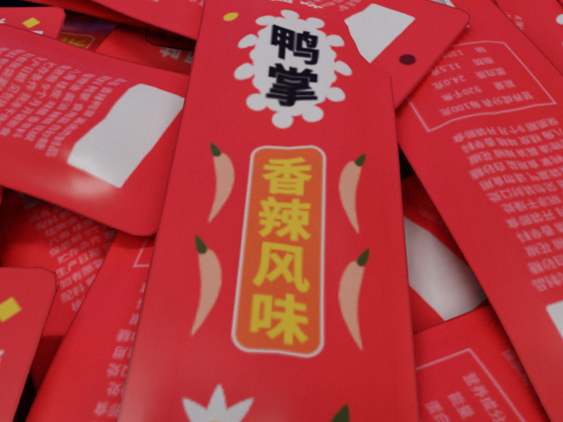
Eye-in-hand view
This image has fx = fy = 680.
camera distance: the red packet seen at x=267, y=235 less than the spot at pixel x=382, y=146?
yes
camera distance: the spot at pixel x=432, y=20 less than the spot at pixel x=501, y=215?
no
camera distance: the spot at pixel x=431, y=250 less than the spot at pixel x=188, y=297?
no
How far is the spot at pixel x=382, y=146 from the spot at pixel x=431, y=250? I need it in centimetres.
3.7
